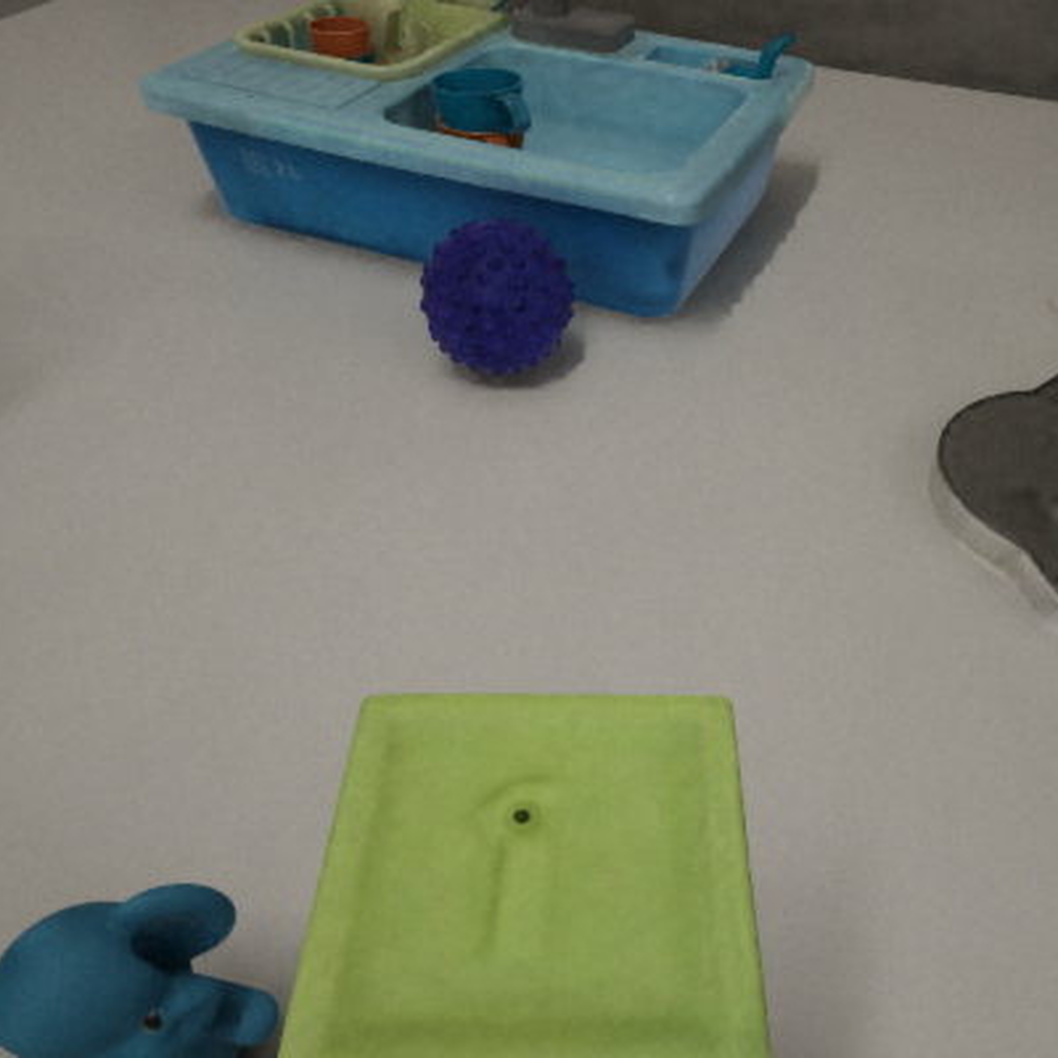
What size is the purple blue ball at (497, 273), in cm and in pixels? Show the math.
Real size ≈ 8.5 cm
Endpoints: (497, 216), (497, 374)
Size in pixels = 374 − 216 = 158 px
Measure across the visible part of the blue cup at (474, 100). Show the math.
Real size ≈ 5.5 cm
Endpoints: (437, 100), (523, 100)
Size in pixels = 523 − 437 = 86 px
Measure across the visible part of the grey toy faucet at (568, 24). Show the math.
Real size ≈ 8.8 cm
Endpoints: (513, 15), (634, 36)
Size in pixels = √((634 − 513)² + (36 − 15)²) = 123 px
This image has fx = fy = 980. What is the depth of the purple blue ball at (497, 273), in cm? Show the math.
Distance from the camera = focal length × real size / size in pixels = 980 × 8.5 / 158 = 52.7 cm
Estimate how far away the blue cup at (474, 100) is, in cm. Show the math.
Distance from the camera = focal length × real size / size in pixels = 980 × 5.5 / 86 = 62.7 cm
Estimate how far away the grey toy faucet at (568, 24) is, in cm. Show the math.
Distance from the camera = focal length × real size / size in pixels = 980 × 8.8 / 123 = 70.1 cm
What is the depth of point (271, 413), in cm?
53.7
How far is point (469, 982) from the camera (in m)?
0.11
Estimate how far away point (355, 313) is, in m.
0.62
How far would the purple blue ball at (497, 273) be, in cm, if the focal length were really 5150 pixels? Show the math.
Distance from the camera = focal length × real size / size in pixels = 5150 × 8.5 / 158 = 277.1 cm
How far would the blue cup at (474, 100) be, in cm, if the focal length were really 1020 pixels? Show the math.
Distance from the camera = focal length × real size / size in pixels = 1020 × 5.5 / 86 = 65.2 cm
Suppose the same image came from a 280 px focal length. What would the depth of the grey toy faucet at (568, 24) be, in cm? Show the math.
Distance from the camera = focal length × real size / size in pixels = 280 × 8.8 / 123 = 20.0 cm
